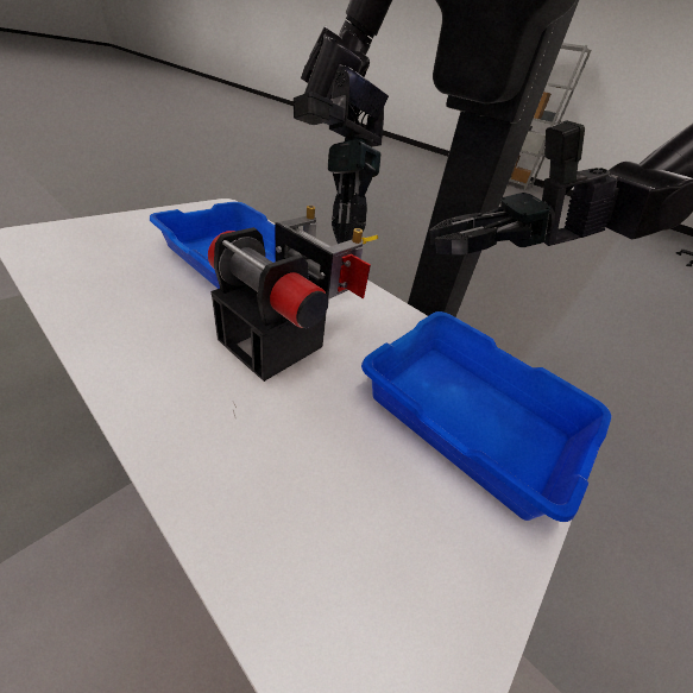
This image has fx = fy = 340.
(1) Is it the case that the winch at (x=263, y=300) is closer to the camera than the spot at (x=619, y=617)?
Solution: yep
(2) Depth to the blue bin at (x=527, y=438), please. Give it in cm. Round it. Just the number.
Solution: 54
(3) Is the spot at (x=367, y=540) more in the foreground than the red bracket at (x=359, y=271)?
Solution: yep
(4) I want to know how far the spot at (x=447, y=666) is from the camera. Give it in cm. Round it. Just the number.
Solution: 34
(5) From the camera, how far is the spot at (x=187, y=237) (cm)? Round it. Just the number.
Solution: 87
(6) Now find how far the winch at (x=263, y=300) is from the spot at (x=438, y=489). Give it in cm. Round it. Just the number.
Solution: 34
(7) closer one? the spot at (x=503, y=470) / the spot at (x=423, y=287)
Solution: spot at (x=503, y=470)
